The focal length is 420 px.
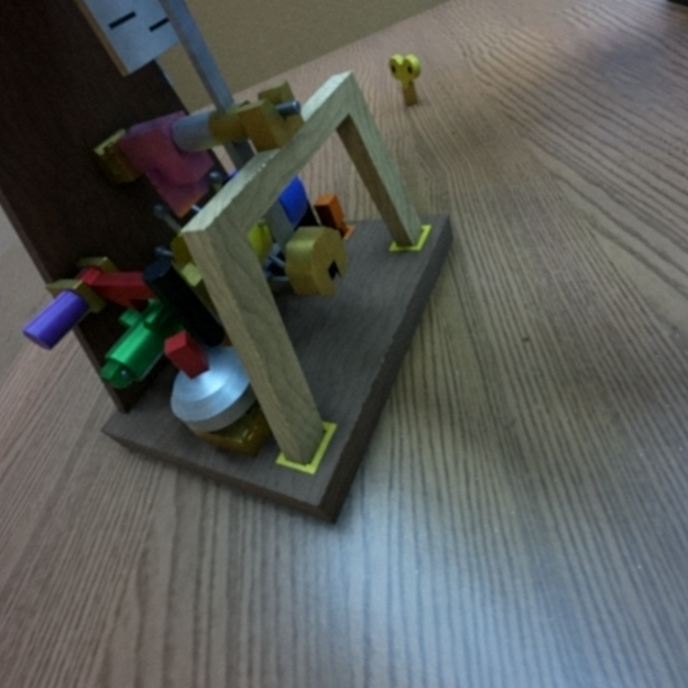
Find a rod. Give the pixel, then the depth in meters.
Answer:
(185, 130), 0.182 meters

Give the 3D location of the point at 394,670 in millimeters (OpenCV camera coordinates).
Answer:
(18, 119, 152)

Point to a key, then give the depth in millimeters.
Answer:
[407, 72], 483 millimeters

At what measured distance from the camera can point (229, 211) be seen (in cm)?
14.4

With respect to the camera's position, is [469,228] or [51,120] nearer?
[51,120]

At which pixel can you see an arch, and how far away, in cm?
[253,332], 15.8 cm

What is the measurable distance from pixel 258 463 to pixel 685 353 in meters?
0.206

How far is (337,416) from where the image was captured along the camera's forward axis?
207 millimetres

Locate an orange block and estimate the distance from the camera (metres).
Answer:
(325, 208), 0.303 metres

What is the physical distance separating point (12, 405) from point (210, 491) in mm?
258

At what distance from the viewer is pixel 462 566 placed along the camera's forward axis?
16.7 cm

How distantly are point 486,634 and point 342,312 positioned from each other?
17.3 centimetres

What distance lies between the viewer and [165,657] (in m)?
0.183

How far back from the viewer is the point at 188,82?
90.2cm

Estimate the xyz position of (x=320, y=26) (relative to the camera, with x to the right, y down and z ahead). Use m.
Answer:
(-0.046, -0.625, 0.834)

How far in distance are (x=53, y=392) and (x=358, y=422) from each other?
301 mm

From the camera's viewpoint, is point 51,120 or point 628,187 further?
point 628,187

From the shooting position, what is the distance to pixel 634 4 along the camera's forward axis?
48.4 cm

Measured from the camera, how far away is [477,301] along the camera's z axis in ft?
0.855

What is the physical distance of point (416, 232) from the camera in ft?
0.922

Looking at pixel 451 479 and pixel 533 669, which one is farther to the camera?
pixel 451 479

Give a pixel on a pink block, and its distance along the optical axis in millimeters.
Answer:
(161, 155), 196 millimeters
